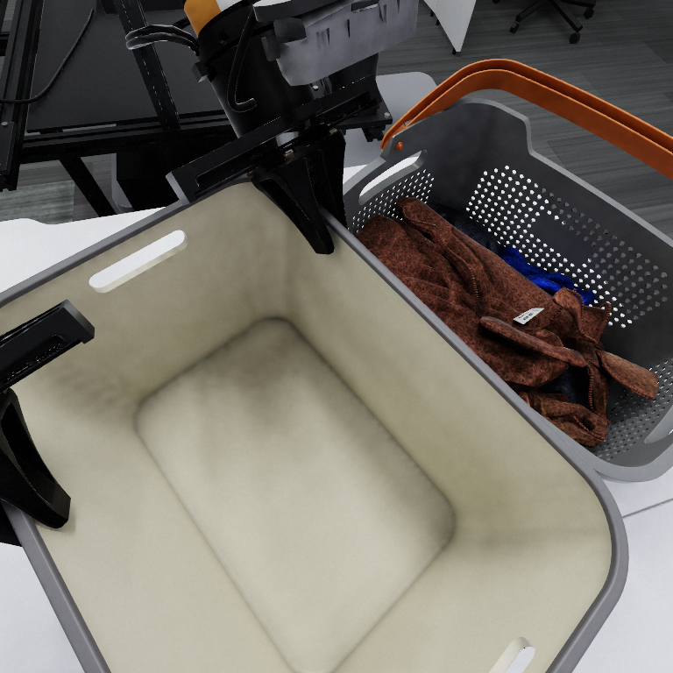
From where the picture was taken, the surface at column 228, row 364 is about 44 cm away.
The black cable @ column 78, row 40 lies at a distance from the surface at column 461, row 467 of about 103 cm.
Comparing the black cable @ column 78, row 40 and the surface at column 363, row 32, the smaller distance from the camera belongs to the surface at column 363, row 32.
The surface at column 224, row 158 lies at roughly 22 cm from the camera.
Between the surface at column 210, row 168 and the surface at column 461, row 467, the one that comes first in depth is the surface at column 210, row 168.
